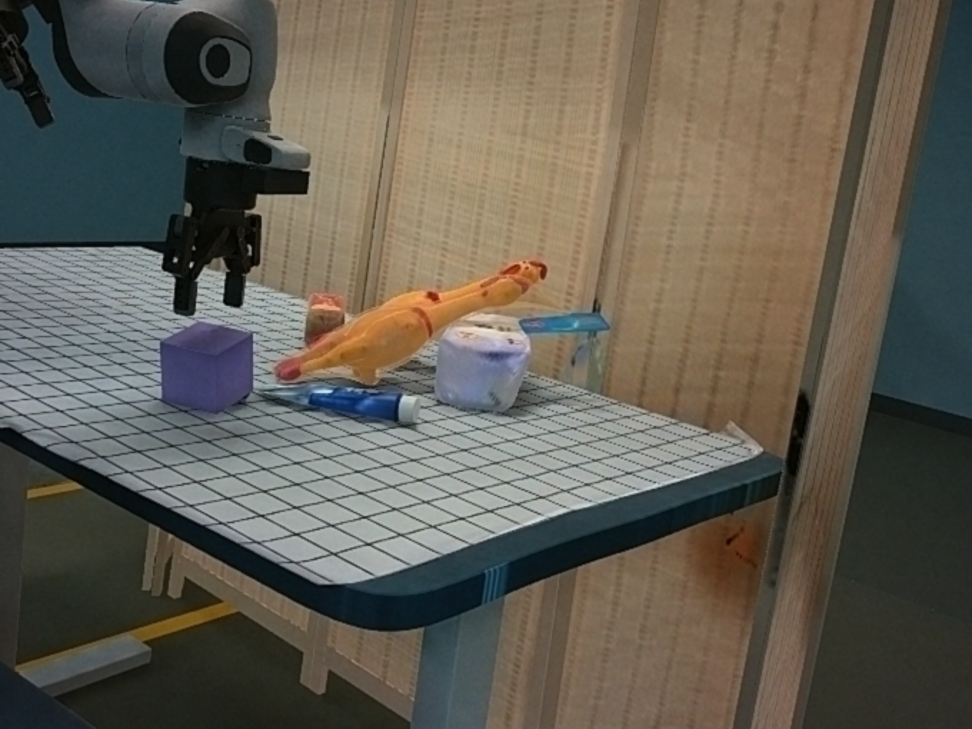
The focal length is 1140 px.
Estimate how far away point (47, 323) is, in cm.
149.2
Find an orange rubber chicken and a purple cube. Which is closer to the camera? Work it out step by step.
Orange rubber chicken: at (386, 349), depth ≈ 140.0 cm
Purple cube: at (223, 360), depth ≈ 121.0 cm
Compare the depths: 121.0 < 140.0
Closer to the camera: purple cube
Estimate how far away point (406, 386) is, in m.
1.449
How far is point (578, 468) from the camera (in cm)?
122.2
